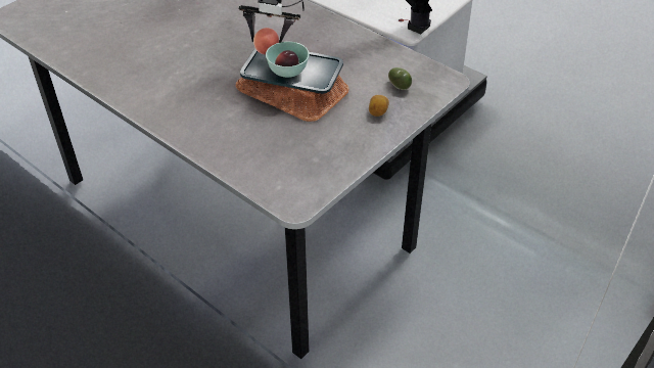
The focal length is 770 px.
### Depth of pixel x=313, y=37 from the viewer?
2.41 meters.

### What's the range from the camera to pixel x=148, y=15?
2.50 meters.

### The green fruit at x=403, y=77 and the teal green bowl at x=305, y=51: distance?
0.29 meters.

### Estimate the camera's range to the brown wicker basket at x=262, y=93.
2.18 meters.

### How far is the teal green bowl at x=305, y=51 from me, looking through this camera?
2.16 meters.

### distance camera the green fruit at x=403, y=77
2.18 meters.

